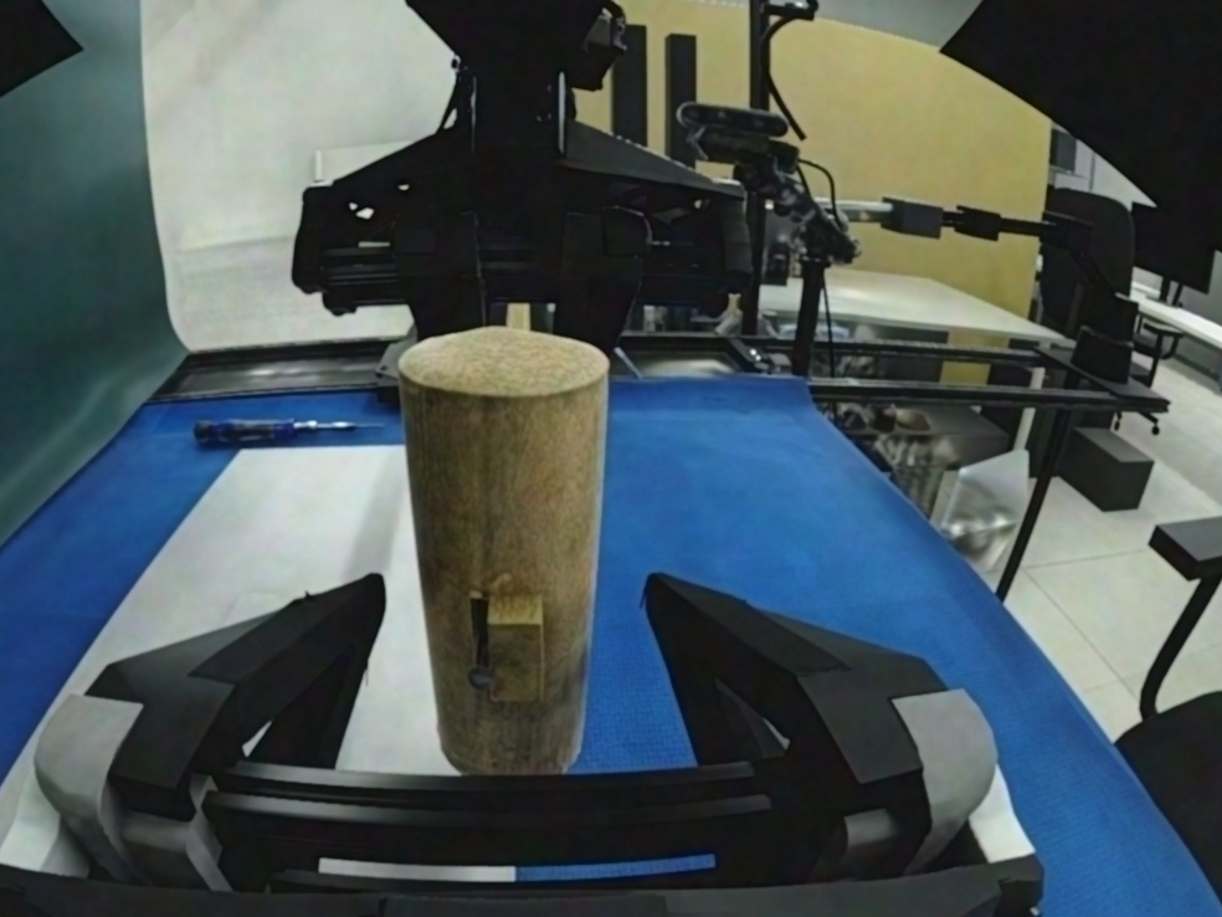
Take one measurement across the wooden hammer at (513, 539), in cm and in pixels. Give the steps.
Real size ≈ 4.0 cm
Edge pixels: (415, 539), (598, 539)
Size in pixels = 598 - 415 = 183 px
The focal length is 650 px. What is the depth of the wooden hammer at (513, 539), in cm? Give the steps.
Distance = focal length * real size / size in pixels = 650 * 4.0 / 183 = 14.2 cm
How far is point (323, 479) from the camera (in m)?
0.446
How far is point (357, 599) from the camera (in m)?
0.140
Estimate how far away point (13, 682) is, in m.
0.274
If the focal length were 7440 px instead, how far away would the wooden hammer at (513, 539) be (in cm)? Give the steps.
Distance = focal length * real size / size in pixels = 7440 * 4.0 / 183 = 162.6 cm
